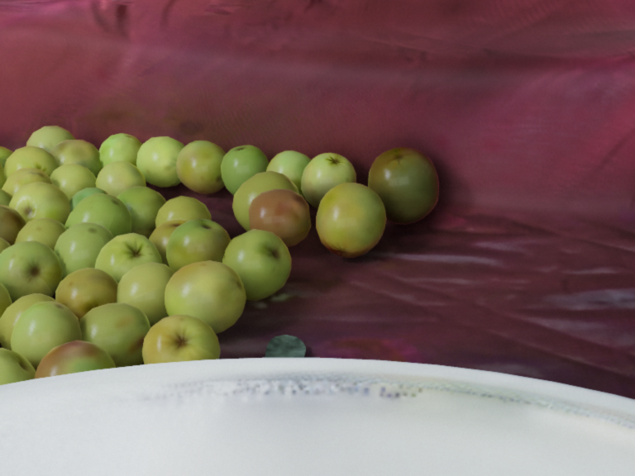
(1) In this image, is the plum at x=200, y=169 over 300 millimeters away from the camera? Yes or no?
Solution: yes
(2) How far apart, point to point, are pixel x=265, y=4 and the plum at x=200, y=169?
Solution: approx 116 millimeters
(3) Which is farther from the spot the photo was taken from, pixel x=5, y=8 or pixel x=269, y=334?
Solution: I think pixel x=5, y=8.
(4) How far off is pixel x=427, y=449 from whoever took this picture?
Solution: Its depth is about 217 millimeters.
